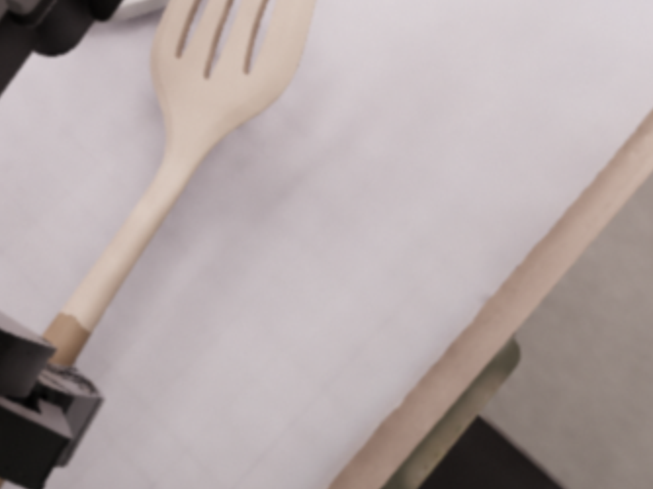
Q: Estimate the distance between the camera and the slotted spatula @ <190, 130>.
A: Looks like 37.8 centimeters.
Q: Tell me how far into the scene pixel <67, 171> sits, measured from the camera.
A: About 41.3 centimeters from the camera.
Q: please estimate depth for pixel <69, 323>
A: That's 35.0 centimeters.
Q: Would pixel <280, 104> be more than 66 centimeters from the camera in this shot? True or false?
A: false
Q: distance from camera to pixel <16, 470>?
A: Estimated at 23.1 centimeters.
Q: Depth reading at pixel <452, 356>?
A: I'd say 43.2 centimeters.
